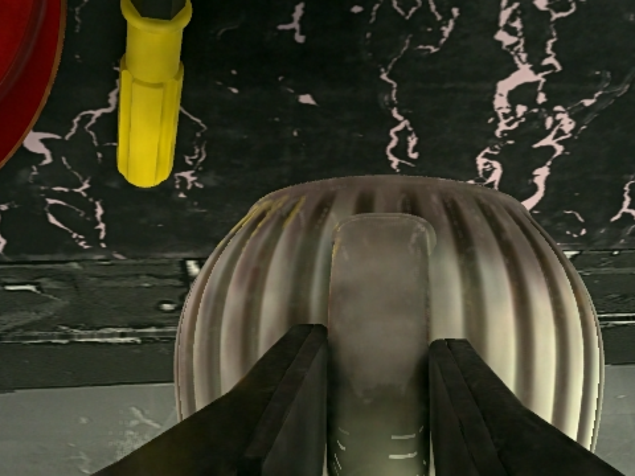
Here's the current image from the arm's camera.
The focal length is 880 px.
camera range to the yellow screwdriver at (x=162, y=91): 28 cm
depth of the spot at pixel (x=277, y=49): 29 cm
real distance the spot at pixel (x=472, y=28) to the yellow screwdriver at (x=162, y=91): 10 cm
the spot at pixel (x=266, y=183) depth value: 35 cm
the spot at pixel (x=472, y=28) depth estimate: 29 cm
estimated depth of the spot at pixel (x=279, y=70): 30 cm
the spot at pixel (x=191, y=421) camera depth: 10 cm
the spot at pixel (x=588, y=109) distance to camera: 32 cm
